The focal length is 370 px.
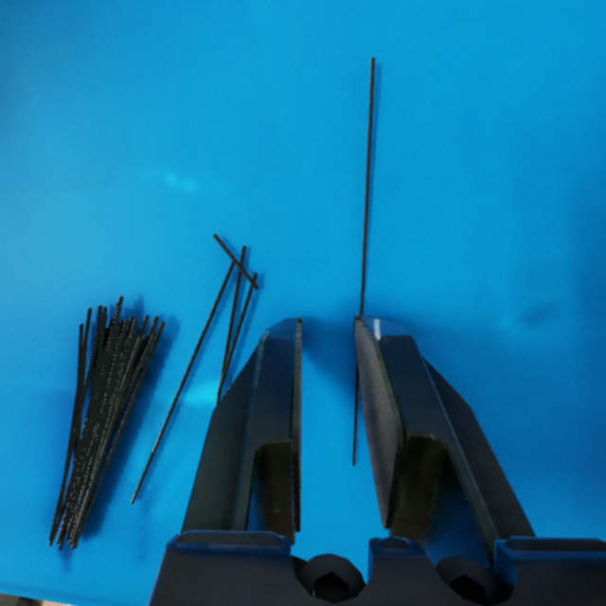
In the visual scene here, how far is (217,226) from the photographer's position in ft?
0.34

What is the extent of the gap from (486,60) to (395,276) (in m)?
0.06

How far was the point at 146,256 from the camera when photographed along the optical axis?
0.11 metres

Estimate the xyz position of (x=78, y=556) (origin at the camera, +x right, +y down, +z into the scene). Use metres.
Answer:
(-0.081, 0.091, 0.135)

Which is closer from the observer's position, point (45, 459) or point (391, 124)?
point (391, 124)

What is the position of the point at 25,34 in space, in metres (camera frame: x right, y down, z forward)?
(-0.069, -0.067, 0.093)

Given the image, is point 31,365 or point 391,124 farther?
point 31,365

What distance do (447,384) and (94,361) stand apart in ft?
0.32

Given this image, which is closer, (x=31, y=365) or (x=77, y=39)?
(x=77, y=39)

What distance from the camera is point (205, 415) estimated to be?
0.390 feet

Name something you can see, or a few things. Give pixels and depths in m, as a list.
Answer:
- thin black wire (368, 133): 0.094 m
- thin black stick (235, 260): 0.103 m

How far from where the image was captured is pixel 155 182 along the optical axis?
0.332ft

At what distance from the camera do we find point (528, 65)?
3.61 inches

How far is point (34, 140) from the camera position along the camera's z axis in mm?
100

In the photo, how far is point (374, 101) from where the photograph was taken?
9.5cm

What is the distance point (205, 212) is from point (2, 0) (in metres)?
0.07

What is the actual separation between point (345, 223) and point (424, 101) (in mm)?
36

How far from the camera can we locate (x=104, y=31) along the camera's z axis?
0.304 ft
